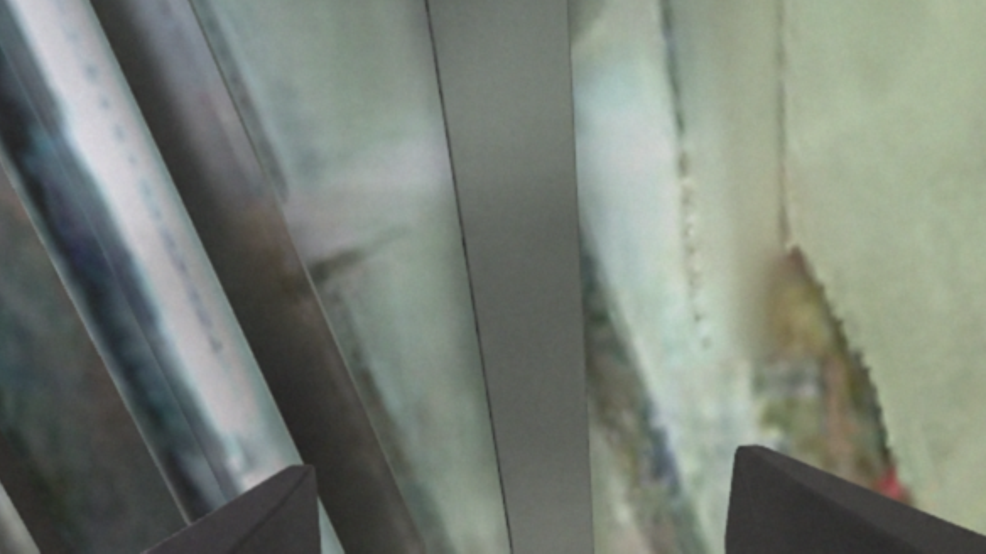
Viewed through the wrist-mounted camera, the dark hook spanner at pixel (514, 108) is displaced vertically from the gripper's boresight by 26 millimeters up.
The gap between the jaw tips and the spot at pixel (666, 107) is about 118 millimeters.
Relative to the camera, the dark hook spanner sits at a depth of 182 millimeters.
